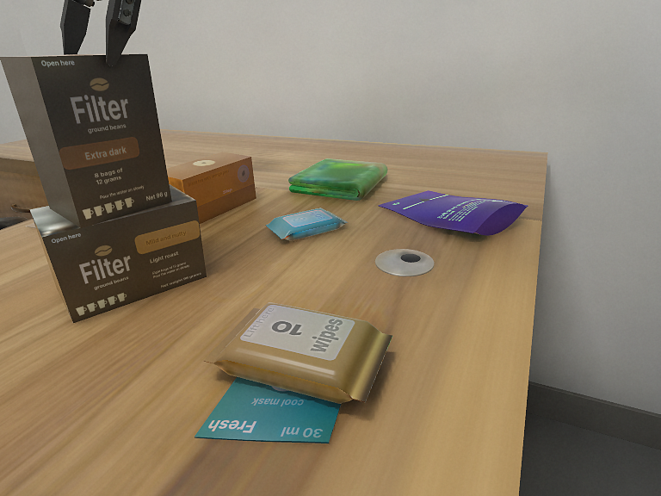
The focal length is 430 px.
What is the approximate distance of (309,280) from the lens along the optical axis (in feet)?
1.602

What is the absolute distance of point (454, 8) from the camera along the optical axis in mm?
968

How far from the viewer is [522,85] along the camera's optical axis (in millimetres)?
971

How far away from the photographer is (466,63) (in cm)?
100.2

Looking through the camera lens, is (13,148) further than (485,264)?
Yes

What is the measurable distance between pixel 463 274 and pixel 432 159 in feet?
1.737

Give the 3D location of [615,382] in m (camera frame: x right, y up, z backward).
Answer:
(0.757, -0.357, -1.152)

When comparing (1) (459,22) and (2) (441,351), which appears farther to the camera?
(1) (459,22)

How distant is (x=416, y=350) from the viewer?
37.2cm

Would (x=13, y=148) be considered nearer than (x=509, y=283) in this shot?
No

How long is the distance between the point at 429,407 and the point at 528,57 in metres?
0.900

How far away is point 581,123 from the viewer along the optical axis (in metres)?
0.952

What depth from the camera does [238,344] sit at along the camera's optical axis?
33.2 cm

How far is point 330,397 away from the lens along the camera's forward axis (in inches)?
12.05

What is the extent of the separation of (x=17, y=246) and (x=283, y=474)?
0.543 m

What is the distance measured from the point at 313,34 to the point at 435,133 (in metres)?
0.407

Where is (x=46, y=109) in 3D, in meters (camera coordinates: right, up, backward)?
(-0.232, 0.113, -0.356)
